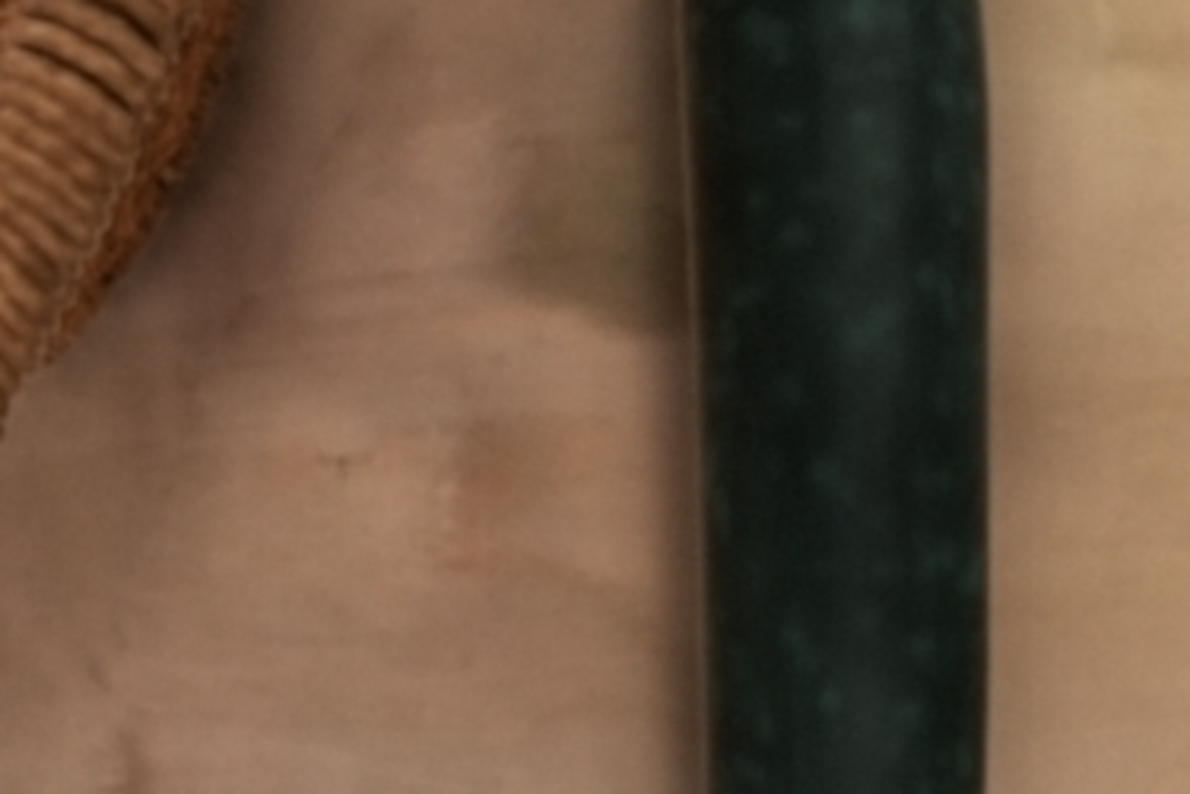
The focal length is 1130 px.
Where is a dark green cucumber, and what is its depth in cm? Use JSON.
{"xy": [886, 595], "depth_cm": 12.6}
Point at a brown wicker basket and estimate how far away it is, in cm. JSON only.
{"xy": [125, 30], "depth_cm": 8.8}
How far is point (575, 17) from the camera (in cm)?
16.8
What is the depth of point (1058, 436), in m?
0.162
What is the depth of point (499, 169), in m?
0.170
